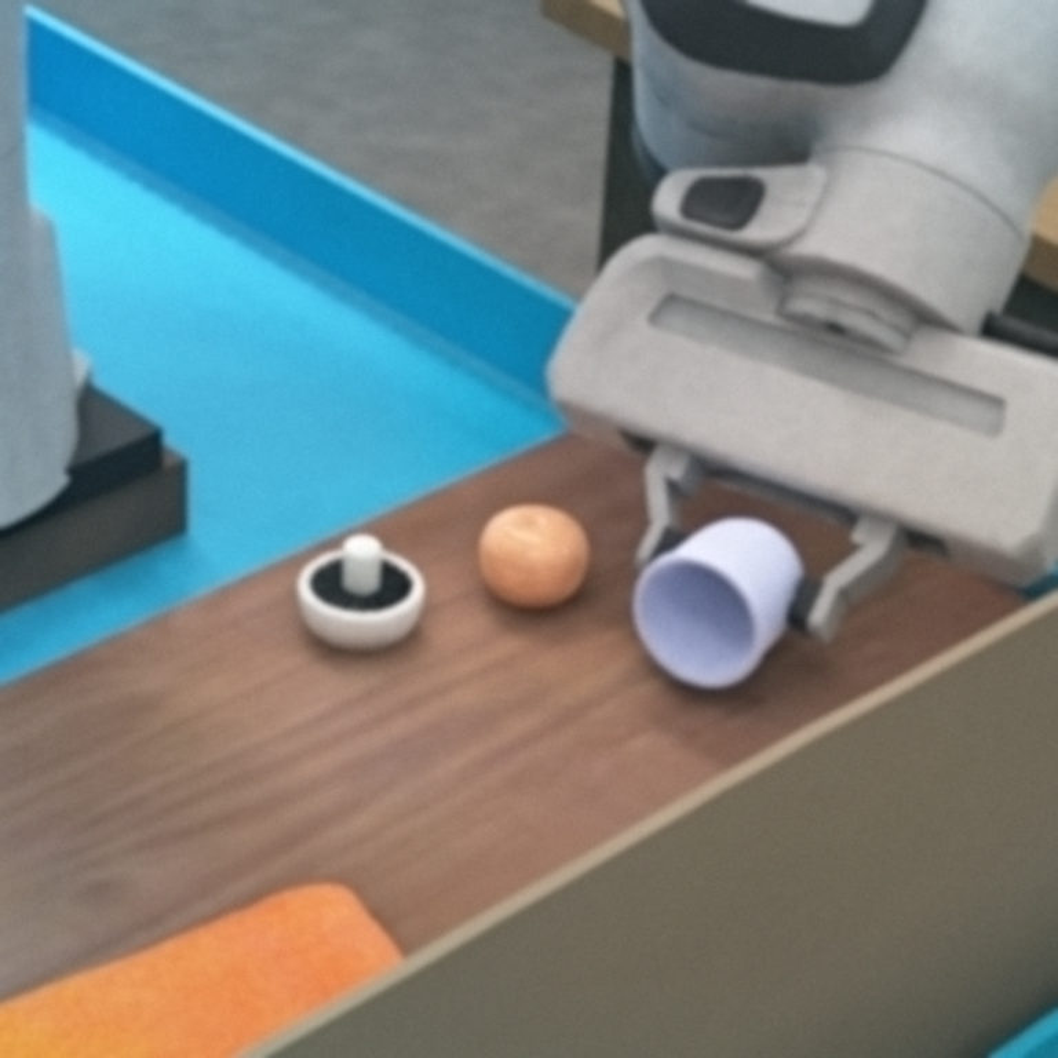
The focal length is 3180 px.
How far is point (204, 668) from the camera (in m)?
1.151
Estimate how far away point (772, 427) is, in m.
1.152
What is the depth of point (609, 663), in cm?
116.9
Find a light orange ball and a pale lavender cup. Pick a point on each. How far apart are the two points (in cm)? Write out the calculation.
Light orange ball: pixel (554, 554), depth ~ 117.7 cm
Pale lavender cup: pixel (740, 605), depth ~ 117.1 cm
Gap across the image ~ 7.1 cm
Depth gap = 117.7 - 117.1 = 0.6 cm
Straight-line distance = sqrt(gap across the image**2 + depth gap**2) = sqrt(7.1**2 + 0.6**2) = 7.1 cm
